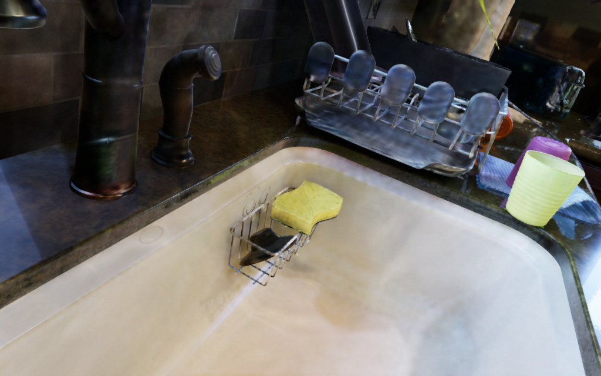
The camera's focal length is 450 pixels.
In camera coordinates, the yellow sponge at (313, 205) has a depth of 621 millimeters.
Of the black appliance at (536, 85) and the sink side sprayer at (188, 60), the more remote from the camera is the black appliance.
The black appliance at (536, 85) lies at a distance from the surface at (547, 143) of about 849 millimeters.
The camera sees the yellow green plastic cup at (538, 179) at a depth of 589 millimeters.
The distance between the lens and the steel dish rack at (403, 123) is 853 millimeters.
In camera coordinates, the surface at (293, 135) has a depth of 688 millimeters.
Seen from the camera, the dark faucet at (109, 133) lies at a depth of 381 millimeters.
